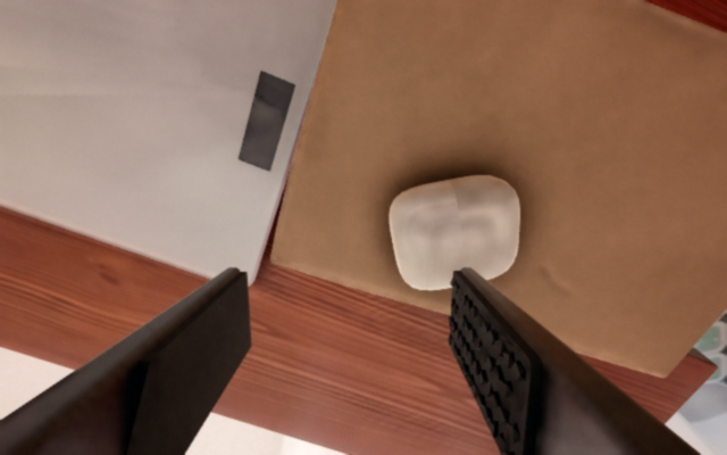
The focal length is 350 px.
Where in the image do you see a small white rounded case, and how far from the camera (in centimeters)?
[425,226], 12.8 centimeters

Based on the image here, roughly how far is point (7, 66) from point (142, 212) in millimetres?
118

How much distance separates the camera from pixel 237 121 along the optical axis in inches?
9.04

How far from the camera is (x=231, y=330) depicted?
91mm

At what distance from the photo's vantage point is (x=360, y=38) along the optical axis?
0.126 meters

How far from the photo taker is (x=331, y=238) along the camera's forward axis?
156 millimetres

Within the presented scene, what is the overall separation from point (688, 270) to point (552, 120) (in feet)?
0.319

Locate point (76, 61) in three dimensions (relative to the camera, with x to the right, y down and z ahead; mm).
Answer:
(-182, -105, 220)

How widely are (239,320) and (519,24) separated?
0.445 ft

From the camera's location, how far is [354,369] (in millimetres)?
334

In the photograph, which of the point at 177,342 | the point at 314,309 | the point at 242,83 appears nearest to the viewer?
the point at 177,342

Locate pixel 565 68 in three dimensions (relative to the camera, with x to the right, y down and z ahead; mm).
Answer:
(74, -58, 128)

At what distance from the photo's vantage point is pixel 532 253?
0.155 m

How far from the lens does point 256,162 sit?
0.240m

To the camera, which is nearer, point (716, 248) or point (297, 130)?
point (716, 248)

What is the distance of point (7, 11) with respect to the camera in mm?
211

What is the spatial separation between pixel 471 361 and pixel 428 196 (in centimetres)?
6.1

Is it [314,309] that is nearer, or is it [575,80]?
[575,80]
